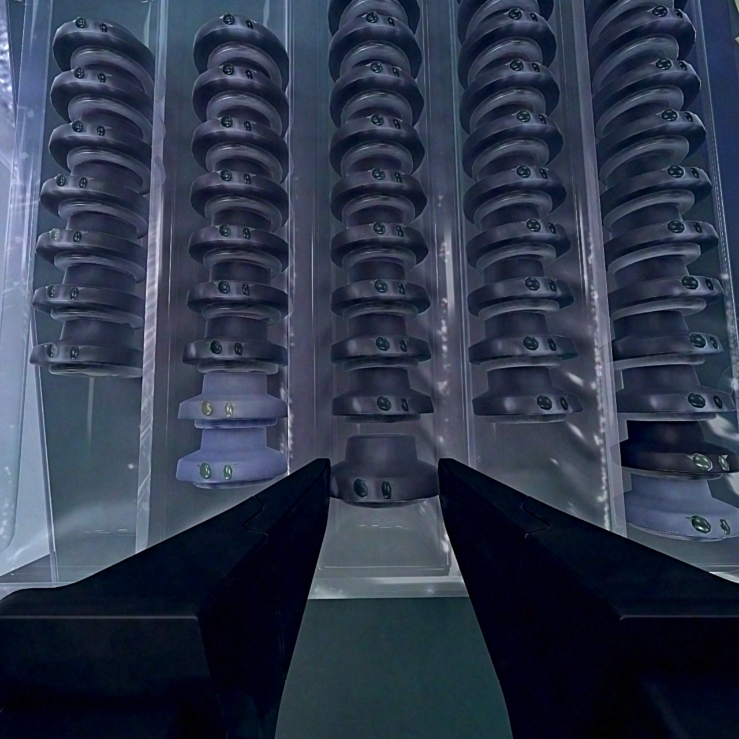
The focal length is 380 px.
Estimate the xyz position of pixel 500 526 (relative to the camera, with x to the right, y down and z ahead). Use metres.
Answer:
(0.025, 0.030, 0.072)

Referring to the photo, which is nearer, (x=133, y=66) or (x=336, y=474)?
(x=336, y=474)

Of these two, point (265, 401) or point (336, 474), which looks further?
point (265, 401)

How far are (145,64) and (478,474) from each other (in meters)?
0.20

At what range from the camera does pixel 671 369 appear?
138mm

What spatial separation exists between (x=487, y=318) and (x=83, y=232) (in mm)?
152

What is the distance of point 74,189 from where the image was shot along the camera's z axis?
13.7 centimetres

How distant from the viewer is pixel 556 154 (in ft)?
0.51

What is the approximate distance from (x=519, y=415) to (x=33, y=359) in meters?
0.17

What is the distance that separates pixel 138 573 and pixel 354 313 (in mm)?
105

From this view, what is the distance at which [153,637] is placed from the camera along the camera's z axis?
0.146ft

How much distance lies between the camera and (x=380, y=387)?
0.450ft

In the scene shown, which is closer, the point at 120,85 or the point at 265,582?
the point at 265,582

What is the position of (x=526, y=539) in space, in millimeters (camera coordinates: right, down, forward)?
(26, 28, 63)

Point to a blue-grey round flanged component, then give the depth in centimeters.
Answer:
[234, 402], 13.0 centimeters

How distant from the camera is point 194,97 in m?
0.15

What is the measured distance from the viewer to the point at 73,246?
0.446ft

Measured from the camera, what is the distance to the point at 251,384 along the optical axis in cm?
14.2
